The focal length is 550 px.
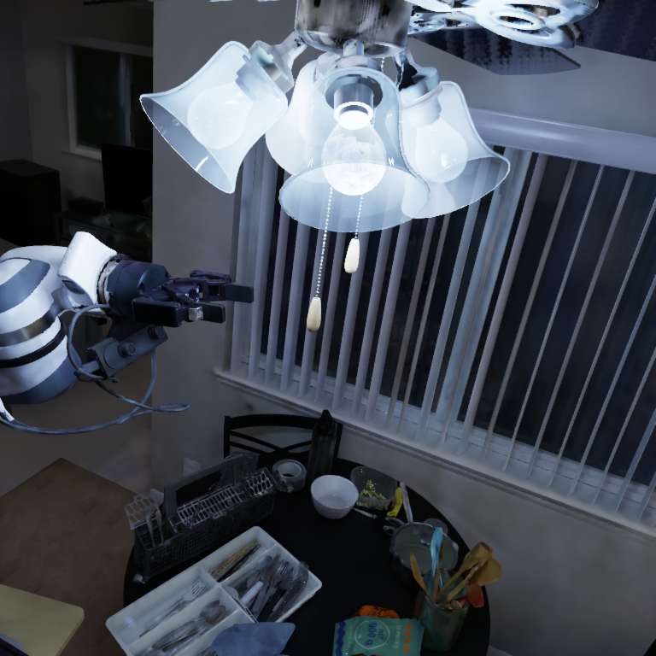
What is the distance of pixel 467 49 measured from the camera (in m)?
0.808

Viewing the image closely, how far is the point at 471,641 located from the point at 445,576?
18.1 centimetres

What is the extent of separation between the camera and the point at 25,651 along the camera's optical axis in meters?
1.177

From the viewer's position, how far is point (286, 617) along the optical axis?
1.481m

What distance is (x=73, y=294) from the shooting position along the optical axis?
691mm

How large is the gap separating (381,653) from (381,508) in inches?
22.31

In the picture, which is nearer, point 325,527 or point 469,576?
point 469,576

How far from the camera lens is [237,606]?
1.458 metres

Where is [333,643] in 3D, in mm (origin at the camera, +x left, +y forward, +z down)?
(-14, 1409, 804)

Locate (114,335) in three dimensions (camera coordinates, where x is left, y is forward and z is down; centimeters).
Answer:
(27.9, 72.0, 0.9)

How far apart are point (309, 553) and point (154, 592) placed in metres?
0.470

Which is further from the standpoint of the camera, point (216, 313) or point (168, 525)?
point (168, 525)

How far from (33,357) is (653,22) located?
72.2 centimetres

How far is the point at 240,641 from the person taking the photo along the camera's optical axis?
4.437ft

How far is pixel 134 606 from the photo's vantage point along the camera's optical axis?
1.421 meters

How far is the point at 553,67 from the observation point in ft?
3.124

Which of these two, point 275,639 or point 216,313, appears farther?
point 275,639
